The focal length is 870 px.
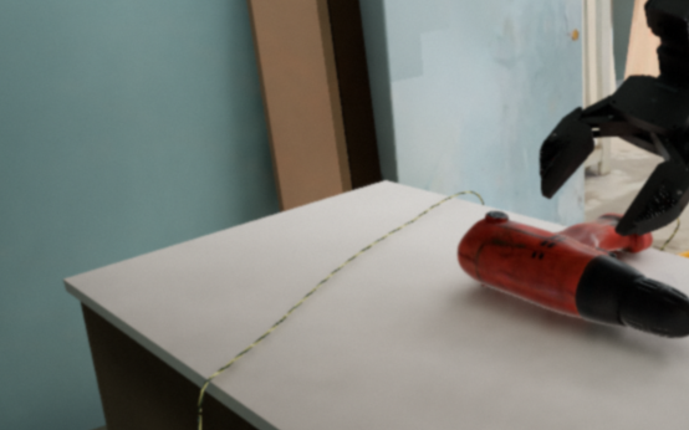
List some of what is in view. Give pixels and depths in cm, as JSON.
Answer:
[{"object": "red black drill", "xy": [570, 286], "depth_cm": 71.4}]

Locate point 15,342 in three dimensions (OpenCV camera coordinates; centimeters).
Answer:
(-59.8, 23.2, 161.6)

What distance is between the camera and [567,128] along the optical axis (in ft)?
2.902

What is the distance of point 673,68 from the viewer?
85.5 centimetres

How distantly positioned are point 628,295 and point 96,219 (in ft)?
3.843

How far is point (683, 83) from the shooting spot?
2.798 ft

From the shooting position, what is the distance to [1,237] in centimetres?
156.3

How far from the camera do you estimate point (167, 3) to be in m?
1.601

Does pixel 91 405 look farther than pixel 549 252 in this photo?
Yes

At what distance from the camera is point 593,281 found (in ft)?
2.303

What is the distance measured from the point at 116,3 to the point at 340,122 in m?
0.476

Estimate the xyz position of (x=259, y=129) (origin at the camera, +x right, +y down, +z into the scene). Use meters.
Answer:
(-0.169, -0.169, 1.742)

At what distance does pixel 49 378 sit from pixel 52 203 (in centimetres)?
33.7

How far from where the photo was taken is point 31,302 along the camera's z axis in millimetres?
1613

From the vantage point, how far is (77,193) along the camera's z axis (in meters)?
1.606

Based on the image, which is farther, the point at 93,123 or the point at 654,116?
the point at 93,123

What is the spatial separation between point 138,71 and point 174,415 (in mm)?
919
